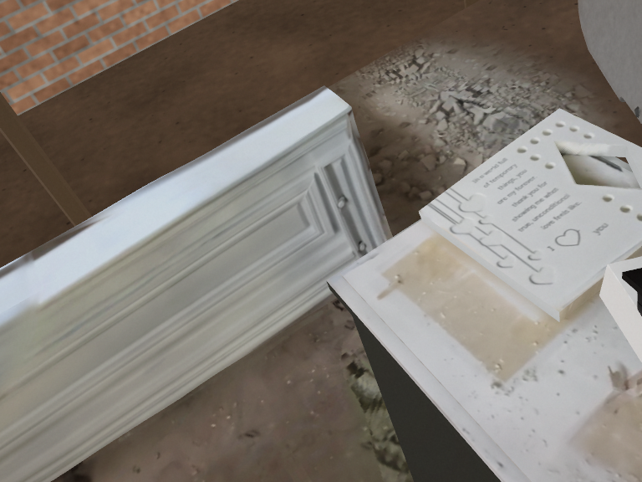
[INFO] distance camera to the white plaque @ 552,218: 2.4 ft
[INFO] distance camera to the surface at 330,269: 6.0 ft
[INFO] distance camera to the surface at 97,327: 5.1 ft
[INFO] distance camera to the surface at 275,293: 5.9 ft
